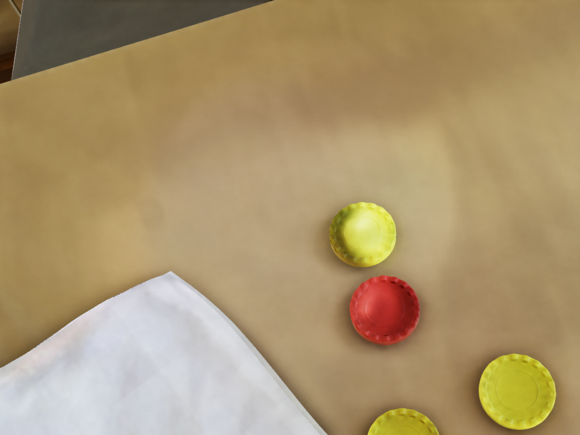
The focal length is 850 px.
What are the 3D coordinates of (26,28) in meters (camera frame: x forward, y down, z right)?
(0.788, -0.174, -0.243)

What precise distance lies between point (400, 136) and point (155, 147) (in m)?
0.125

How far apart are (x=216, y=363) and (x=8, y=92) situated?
20.4 centimetres

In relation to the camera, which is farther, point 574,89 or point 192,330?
point 574,89

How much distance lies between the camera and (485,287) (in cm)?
38.6

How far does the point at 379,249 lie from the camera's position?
1.294ft

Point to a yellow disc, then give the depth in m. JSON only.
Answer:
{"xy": [503, 389], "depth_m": 0.360}

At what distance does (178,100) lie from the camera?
45.1 cm

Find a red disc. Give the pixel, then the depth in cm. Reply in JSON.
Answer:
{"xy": [380, 305], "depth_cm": 38.3}

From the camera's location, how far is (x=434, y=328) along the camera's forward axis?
1.250 ft

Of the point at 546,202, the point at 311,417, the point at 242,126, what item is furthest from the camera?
the point at 242,126

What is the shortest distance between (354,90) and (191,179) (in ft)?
0.313

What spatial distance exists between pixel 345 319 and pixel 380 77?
0.132 m

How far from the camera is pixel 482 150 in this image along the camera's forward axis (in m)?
0.415

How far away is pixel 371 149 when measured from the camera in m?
0.423

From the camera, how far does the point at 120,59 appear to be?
18.41 inches

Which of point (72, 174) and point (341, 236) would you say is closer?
point (341, 236)

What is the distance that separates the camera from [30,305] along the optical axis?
16.22 inches

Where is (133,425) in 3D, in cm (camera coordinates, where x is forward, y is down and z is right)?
(36.3, 8.9, -6.6)
